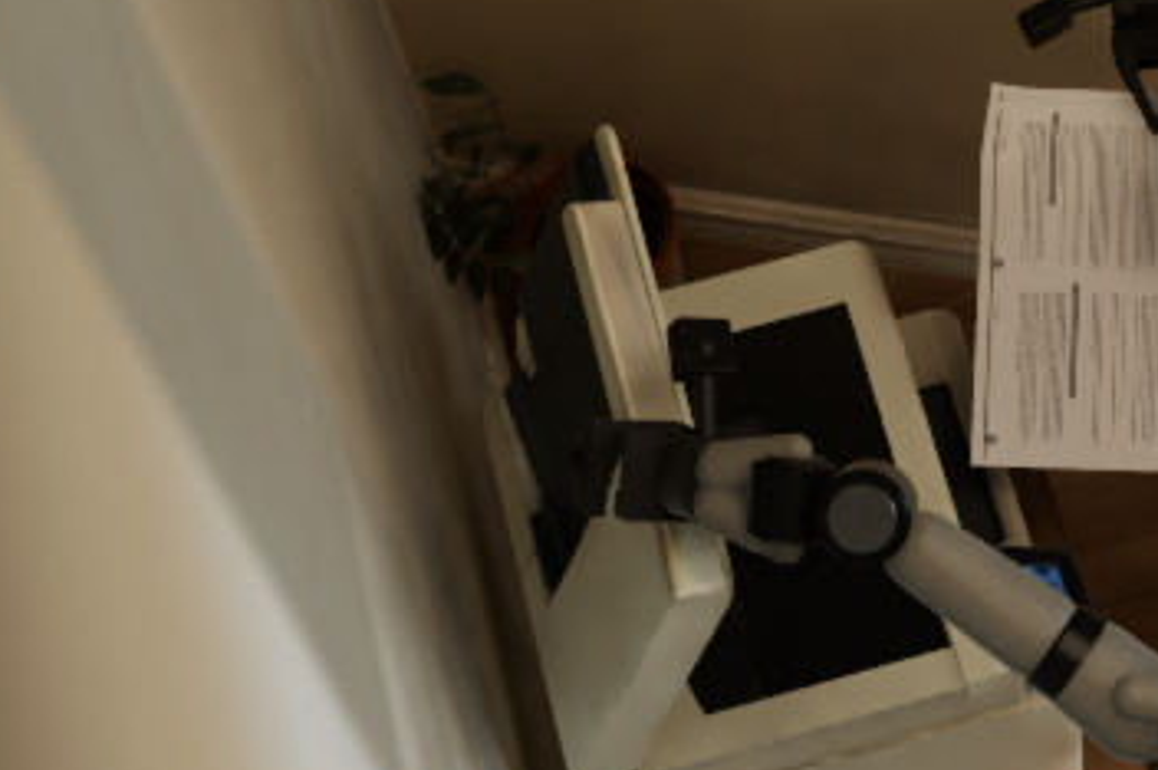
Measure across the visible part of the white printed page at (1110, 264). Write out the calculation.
Physical size ≈ 29.4 cm
Endpoints: (1103, 469), (1116, 105)
Size in pixels = √((1116 − 1103)² + (469 − 105)²) = 364 px
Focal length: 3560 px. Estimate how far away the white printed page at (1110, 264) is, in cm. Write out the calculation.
Distance = focal length × physical size / size in pixels = 3560 × 29.4 / 364 = 287.5 cm
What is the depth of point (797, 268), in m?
2.953
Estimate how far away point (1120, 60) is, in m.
2.865
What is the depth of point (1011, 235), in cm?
285.6
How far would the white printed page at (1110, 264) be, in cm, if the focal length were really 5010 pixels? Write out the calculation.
Distance = focal length × physical size / size in pixels = 5010 × 29.4 / 364 = 404.7 cm
